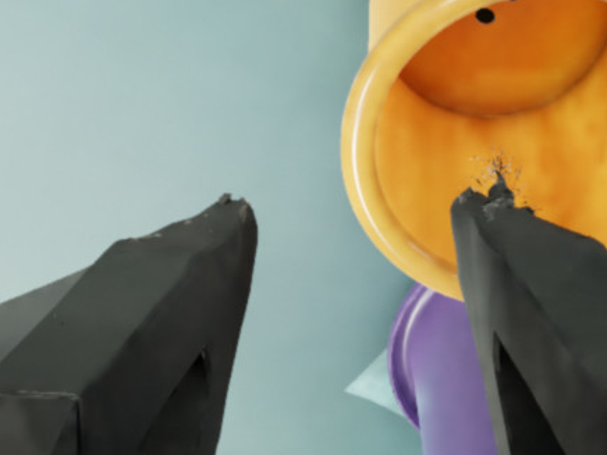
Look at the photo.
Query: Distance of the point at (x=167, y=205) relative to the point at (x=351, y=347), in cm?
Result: around 5.7 cm
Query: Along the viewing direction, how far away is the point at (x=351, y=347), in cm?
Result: around 28.4 cm
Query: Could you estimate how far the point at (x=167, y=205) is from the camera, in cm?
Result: around 26.3 cm
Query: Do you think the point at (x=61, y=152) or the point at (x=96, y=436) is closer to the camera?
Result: the point at (x=96, y=436)
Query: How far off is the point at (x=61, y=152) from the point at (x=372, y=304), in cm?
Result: around 7.9 cm
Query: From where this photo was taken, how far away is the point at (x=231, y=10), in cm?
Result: around 23.8 cm
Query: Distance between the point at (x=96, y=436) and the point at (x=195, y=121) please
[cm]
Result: around 16.1 cm
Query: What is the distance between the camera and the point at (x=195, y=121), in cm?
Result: around 25.2 cm
